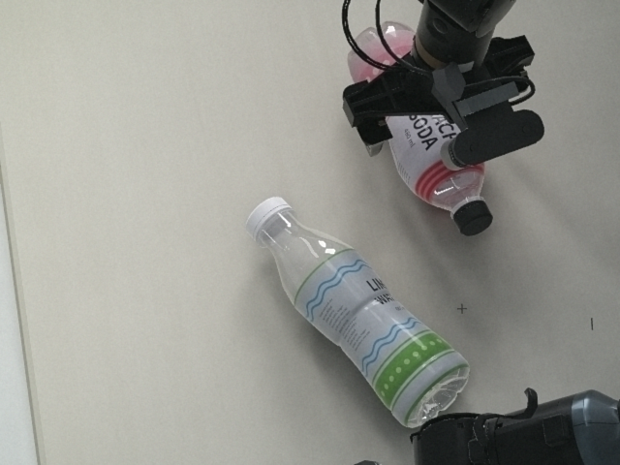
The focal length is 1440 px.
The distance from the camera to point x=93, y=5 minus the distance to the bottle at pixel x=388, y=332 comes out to twenty-six centimetres.
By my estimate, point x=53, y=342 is one hundred twenty-one centimetres from the camera.
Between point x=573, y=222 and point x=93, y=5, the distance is fifty centimetres.
